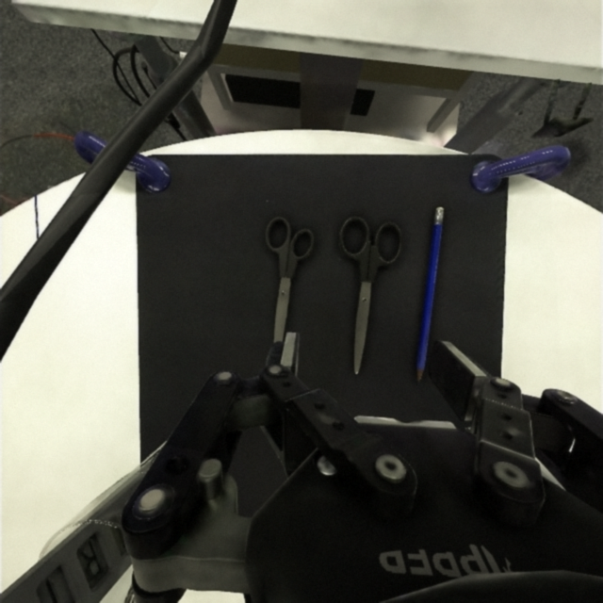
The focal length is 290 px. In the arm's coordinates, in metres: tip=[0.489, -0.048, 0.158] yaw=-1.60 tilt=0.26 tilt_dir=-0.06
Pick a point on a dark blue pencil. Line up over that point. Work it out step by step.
Dark blue pencil: at (434, 261)
Where the gripper would land: (336, 321)
Offset right in the image ≈ 0.090 m
Offset up in the image ≈ 0.065 m
Image right, in the arm's axes = (cos(yaw), sin(yaw)) = (cos(-1.60), sin(-1.60)) = (-0.029, -1.000)
Image up, in the arm's axes = (-sin(yaw), cos(yaw)) = (1.000, -0.029)
Move = offset right × image right + offset up × image up = 0.090 × (-0.029, -1.000) + 0.065 × (1.000, -0.029) = (0.062, -0.092) m
Goal = tip + move = (0.489, -0.048) + (0.062, -0.092) = (0.551, -0.140) m
Distance to move = √(0.062² + (-0.092)²) = 0.111 m
Lined up before the move (within 0.02 m)? 0.111 ≥ 0.02, so no
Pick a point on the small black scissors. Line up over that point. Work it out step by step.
Small black scissors: at (290, 271)
Where the gripper would land: (336, 321)
Offset right in the image ≈ -0.049 m
Offset up in the image ≈ 0.048 m
Image right, in the arm's axes = (cos(yaw), sin(yaw)) = (cos(-1.60), sin(-1.60)) = (-0.029, -1.000)
Image up, in the arm's axes = (-sin(yaw), cos(yaw)) = (1.000, -0.029)
Move = offset right × image right + offset up × image up = -0.049 × (-0.029, -1.000) + 0.048 × (1.000, -0.029) = (0.049, 0.048) m
Goal = tip + move = (0.489, -0.048) + (0.049, 0.048) = (0.538, 0.000) m
Distance to move = √(0.049² + 0.048²) = 0.069 m
Lined up before the move (within 0.02 m)? 0.069 ≥ 0.02, so no
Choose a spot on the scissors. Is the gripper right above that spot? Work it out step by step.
Scissors: at (367, 260)
Where the gripper would land: (336, 321)
Offset right in the image ≈ 0.025 m
Offset up in the image ≈ 0.063 m
Image right, in the arm's axes = (cos(yaw), sin(yaw)) = (cos(-1.60), sin(-1.60)) = (-0.029, -1.000)
Image up, in the arm's axes = (-sin(yaw), cos(yaw)) = (1.000, -0.029)
Move = offset right × image right + offset up × image up = 0.025 × (-0.029, -1.000) + 0.063 × (1.000, -0.029) = (0.062, -0.027) m
Goal = tip + move = (0.489, -0.048) + (0.062, -0.027) = (0.551, -0.075) m
Distance to move = √(0.062² + (-0.027)²) = 0.068 m
Lined up (within 0.02 m)? 0.068 ≥ 0.02, so no
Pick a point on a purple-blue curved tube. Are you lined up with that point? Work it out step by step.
Purple-blue curved tube: at (530, 161)
Where the gripper would land: (336, 321)
Offset right in the image ≈ 0.161 m
Offset up in the image ≈ 0.156 m
Image right, in the arm's axes = (cos(yaw), sin(yaw)) = (cos(-1.60), sin(-1.60)) = (-0.029, -1.000)
Image up, in the arm's axes = (-sin(yaw), cos(yaw)) = (1.000, -0.029)
Move = offset right × image right + offset up × image up = 0.161 × (-0.029, -1.000) + 0.156 × (1.000, -0.029) = (0.151, -0.166) m
Goal = tip + move = (0.489, -0.048) + (0.151, -0.166) = (0.640, -0.214) m
Distance to move = √(0.151² + (-0.166)²) = 0.224 m
Lined up (within 0.02 m)? 0.224 ≥ 0.02, so no
